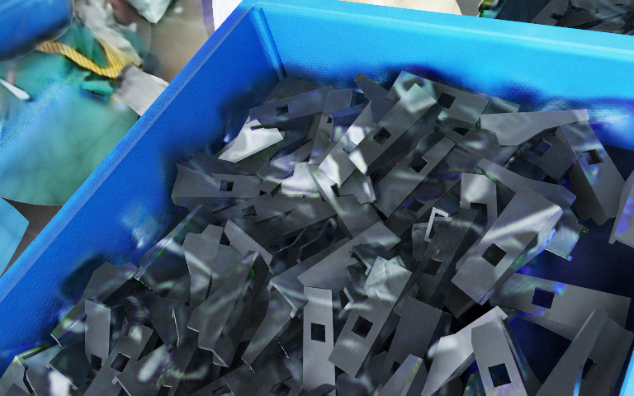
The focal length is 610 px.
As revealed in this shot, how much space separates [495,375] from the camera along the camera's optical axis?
0.222 metres

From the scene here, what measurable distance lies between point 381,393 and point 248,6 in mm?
230

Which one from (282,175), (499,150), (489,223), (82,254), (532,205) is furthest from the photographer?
(282,175)

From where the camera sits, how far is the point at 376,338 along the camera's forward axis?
9.28 inches

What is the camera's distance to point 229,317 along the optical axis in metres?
0.242

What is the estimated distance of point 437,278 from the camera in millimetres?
239

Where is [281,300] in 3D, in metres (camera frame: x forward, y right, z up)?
(0.258, -0.015, -0.043)

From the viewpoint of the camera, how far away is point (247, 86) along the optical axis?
35.8 centimetres

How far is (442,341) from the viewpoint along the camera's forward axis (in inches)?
8.99

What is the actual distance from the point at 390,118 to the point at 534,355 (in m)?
0.120

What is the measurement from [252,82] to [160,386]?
0.602 ft

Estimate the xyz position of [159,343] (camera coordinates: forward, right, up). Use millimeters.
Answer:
(288, -74, -69)

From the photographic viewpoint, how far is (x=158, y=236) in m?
0.330

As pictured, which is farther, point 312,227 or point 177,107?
point 177,107

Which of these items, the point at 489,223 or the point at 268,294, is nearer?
the point at 489,223

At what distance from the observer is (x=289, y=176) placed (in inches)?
12.39

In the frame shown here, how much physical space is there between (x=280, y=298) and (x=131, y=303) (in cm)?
7.5
